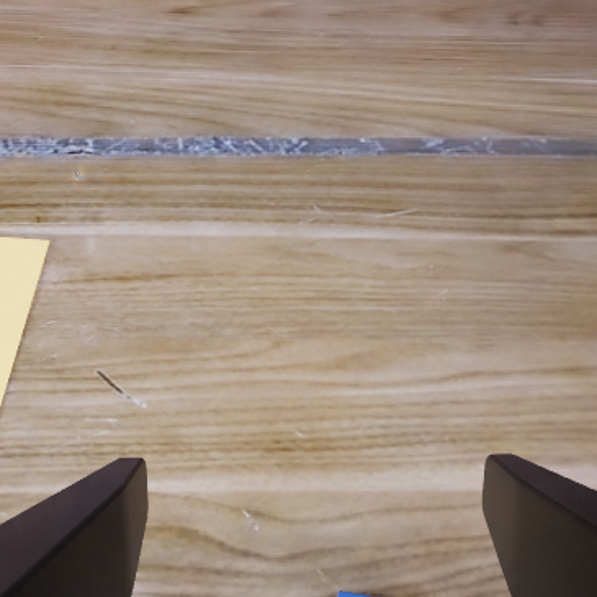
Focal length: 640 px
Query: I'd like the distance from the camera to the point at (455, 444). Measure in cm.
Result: 36.1 centimeters.
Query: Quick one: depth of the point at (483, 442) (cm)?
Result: 36.2 centimeters.
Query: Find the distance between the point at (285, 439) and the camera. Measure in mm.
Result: 359 millimeters.
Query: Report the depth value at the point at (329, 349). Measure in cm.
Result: 39.2 centimeters.
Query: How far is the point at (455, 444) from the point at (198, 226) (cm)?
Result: 22.1 centimeters.
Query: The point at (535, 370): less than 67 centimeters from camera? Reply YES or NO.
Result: YES.
